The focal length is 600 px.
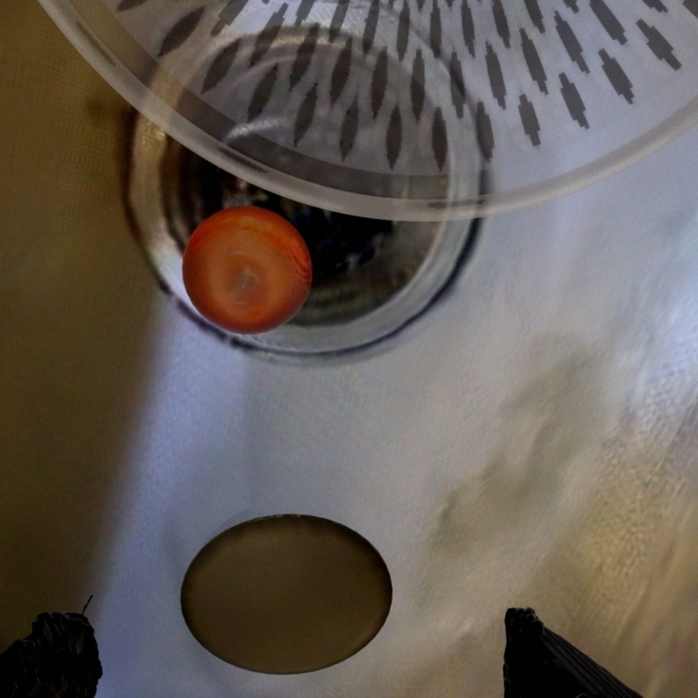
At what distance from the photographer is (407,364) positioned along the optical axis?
21.5 centimetres

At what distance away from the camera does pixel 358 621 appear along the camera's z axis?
233 mm

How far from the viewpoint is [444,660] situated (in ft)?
0.836

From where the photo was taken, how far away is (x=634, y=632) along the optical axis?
0.216m

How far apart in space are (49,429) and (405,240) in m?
0.146

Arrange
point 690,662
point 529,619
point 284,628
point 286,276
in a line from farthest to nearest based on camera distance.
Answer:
point 284,628 → point 690,662 → point 286,276 → point 529,619

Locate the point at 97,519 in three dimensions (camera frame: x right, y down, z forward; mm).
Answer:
(-96, 65, 231)

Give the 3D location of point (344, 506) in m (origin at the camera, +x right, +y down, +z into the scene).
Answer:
(-0.002, 0.061, 0.232)

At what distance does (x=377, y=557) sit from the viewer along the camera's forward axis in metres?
0.226

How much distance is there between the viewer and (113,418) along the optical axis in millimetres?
218

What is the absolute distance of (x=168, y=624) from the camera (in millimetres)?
246

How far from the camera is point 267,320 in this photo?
0.180 metres

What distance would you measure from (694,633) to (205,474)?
0.175 meters

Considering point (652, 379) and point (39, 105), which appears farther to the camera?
point (652, 379)

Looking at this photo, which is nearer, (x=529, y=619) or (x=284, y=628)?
(x=529, y=619)

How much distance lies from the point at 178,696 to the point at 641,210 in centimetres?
26.2

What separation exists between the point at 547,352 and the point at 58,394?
0.173 m
